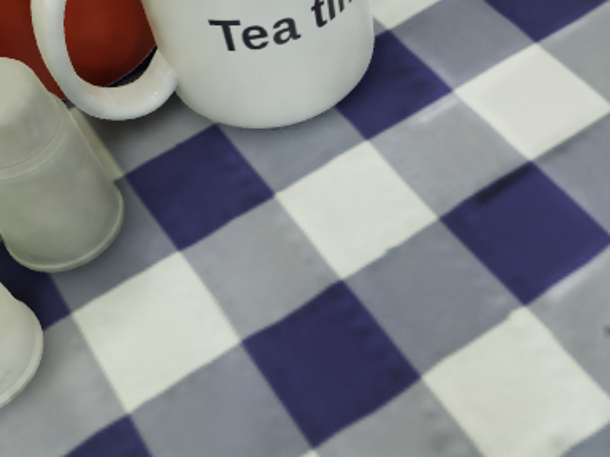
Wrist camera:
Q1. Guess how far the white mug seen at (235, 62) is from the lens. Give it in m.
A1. 0.305 metres or so.

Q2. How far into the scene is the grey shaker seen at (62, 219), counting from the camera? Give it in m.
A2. Roughly 0.294 metres from the viewpoint.

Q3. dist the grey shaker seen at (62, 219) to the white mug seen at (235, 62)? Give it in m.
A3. Roughly 0.078 metres in a straight line.

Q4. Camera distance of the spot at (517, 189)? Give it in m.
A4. I'd estimate 0.307 metres.

